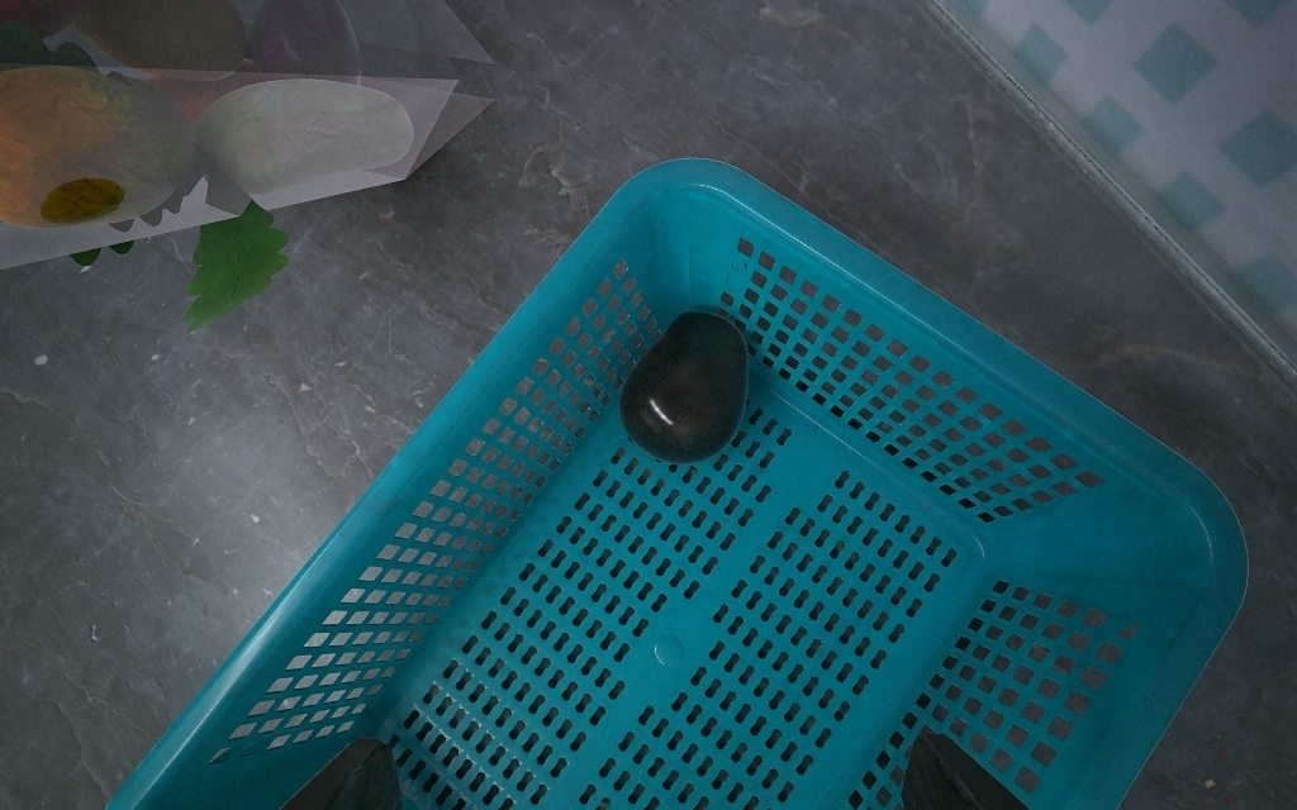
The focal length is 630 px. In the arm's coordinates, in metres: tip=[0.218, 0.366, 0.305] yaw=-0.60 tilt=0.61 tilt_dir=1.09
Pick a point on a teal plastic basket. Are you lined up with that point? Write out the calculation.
Teal plastic basket: pixel (1138, 560)
Where the gripper would land if lowered straight down: (684, 602)
Gap right in the picture ≈ 0.169 m
Gap up in the picture ≈ 0.024 m
Picture right, in the arm's axes = (cos(yaw), sin(yaw)) = (cos(-0.60), sin(-0.60)) = (0.825, -0.565)
Picture up, in the arm's axes = (-sin(yaw), cos(yaw)) = (0.565, 0.825)
Move = gap right × picture right + gap up × picture up = 0.169 × (0.825, -0.565) + 0.024 × (0.565, 0.825) = (0.153, -0.076) m
Target = tip + move = (0.218, 0.366) + (0.153, -0.076) = (0.371, 0.290) m
Length of the move = √(0.153² + (-0.076)²) = 0.171 m
Lined up (within 0.02 m)? 0.171 ≥ 0.02, so no
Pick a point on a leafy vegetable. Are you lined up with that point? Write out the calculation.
Leafy vegetable: pixel (248, 253)
Where the gripper would land if lowered straight down: (684, 602)
Gap right in the picture ≈ -0.177 m
Gap up in the picture ≈ 0.149 m
Picture right, in the arm's axes = (cos(yaw), sin(yaw)) = (cos(-0.60), sin(-0.60)) = (0.825, -0.565)
Picture up, in the arm's axes = (-sin(yaw), cos(yaw)) = (0.565, 0.825)
Move = gap right × picture right + gap up × picture up = -0.177 × (0.825, -0.565) + 0.149 × (0.565, 0.825) = (-0.062, 0.223) m
Target = tip + move = (0.218, 0.366) + (-0.062, 0.223) = (0.156, 0.589) m
Length of the move = √((-0.062)² + 0.223²) = 0.231 m
Lined up (within 0.02 m)? 0.231 ≥ 0.02, so no
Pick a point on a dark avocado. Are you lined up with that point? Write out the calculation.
Dark avocado: pixel (670, 404)
Where the gripper would land if lowered straight down: (684, 602)
Gap right in the picture ≈ -0.003 m
Gap up in the picture ≈ 0.090 m
Picture right, in the arm's axes = (cos(yaw), sin(yaw)) = (cos(-0.60), sin(-0.60)) = (0.825, -0.565)
Picture up, in the arm's axes = (-sin(yaw), cos(yaw)) = (0.565, 0.825)
Move = gap right × picture right + gap up × picture up = -0.003 × (0.825, -0.565) + 0.090 × (0.565, 0.825) = (0.048, 0.076) m
Target = tip + move = (0.218, 0.366) + (0.048, 0.076) = (0.266, 0.442) m
Length of the move = √(0.048² + 0.076²) = 0.090 m
Lined up (within 0.02 m)? 0.090 ≥ 0.02, so no
